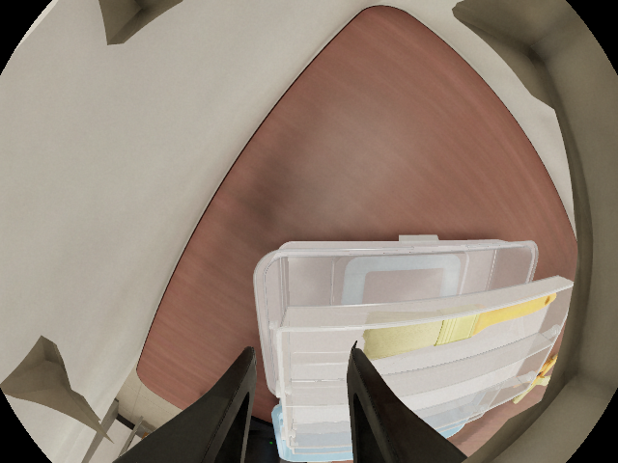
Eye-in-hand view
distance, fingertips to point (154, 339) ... 0.25 m
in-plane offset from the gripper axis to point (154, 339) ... Left 0.19 m, down 0.13 m
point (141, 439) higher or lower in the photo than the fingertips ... Lower
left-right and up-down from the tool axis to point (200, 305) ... Left 0.11 m, down 0.07 m
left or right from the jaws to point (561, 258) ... Right
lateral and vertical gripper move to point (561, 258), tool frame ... Right 0.39 m, down 0.04 m
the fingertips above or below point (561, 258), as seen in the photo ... Below
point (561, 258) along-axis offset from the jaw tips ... 0.13 m
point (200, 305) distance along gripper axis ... 0.11 m
